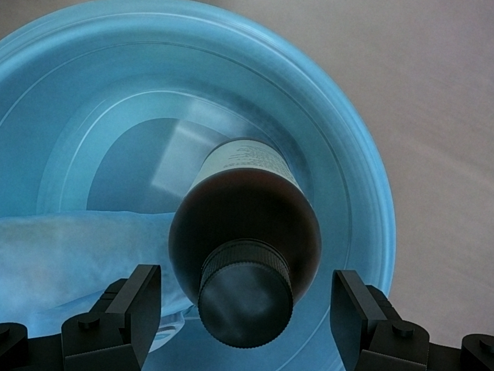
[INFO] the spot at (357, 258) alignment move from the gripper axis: 2 inches right / 1 inch down
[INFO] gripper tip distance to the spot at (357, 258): 5 inches
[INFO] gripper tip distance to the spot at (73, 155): 9 inches
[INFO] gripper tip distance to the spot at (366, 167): 4 inches
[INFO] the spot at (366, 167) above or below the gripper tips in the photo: above
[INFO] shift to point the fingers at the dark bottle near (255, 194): 0 inches right and 1 inch up
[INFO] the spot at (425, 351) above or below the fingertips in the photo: below
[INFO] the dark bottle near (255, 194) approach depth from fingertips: 1 inch
